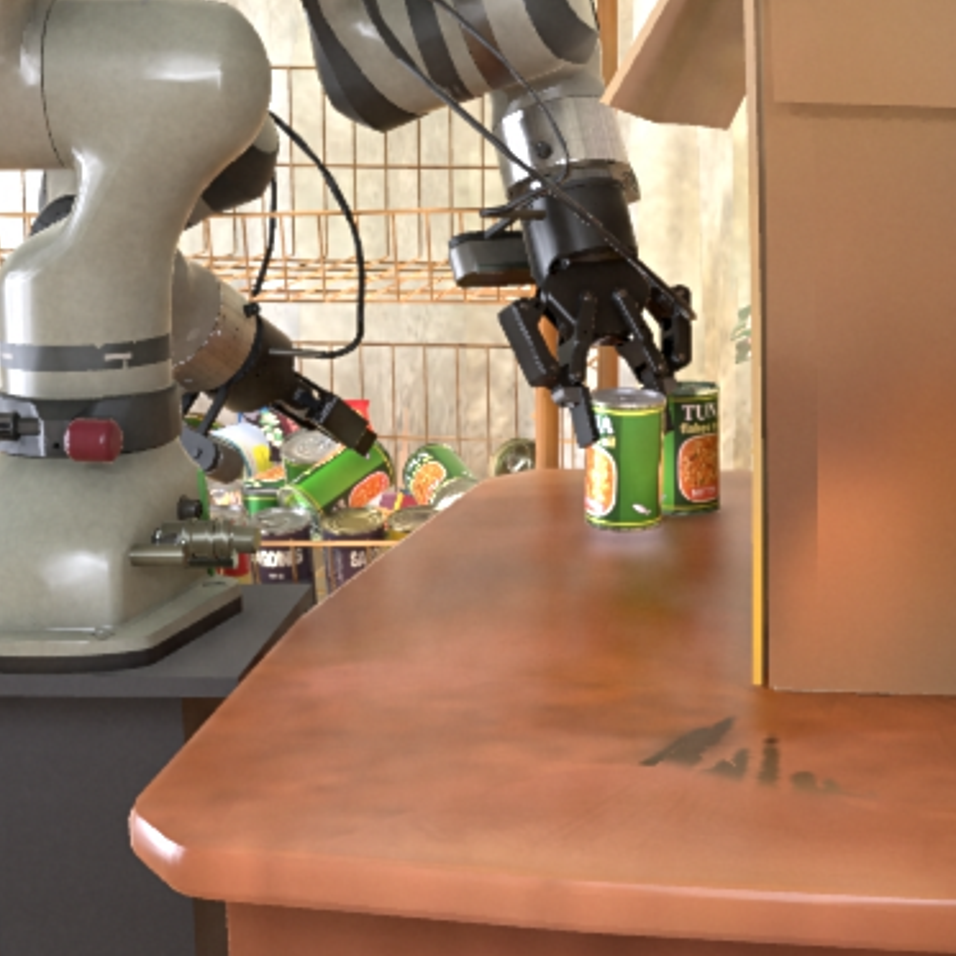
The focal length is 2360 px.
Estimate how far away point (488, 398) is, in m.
2.23
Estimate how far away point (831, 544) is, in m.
1.21
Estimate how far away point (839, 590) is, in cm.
121.0
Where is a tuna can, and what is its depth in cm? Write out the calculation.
Pixel: (634, 447)
Opposite edges: (623, 532), (626, 387)
Size in pixels = √((626 − 623)² + (532 − 387)²) = 145 px
Physical size ≈ 10.3 cm
Depth = focal length × physical size ÷ size in pixels = 2360 × 10.3 ÷ 145 = 167.6 cm
